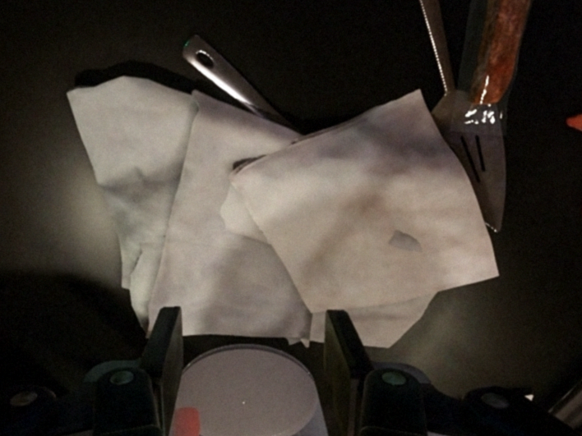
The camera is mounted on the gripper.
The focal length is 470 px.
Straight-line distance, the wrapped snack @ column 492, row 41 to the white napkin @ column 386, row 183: 5 inches.
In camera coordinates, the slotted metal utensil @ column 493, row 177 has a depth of 16 inches.
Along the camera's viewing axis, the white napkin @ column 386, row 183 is 14 inches out.
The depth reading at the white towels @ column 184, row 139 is 14 inches.
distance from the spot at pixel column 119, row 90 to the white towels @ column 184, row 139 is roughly 2 inches
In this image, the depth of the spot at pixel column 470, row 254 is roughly 15 inches.
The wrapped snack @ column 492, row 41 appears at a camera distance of 14 inches.
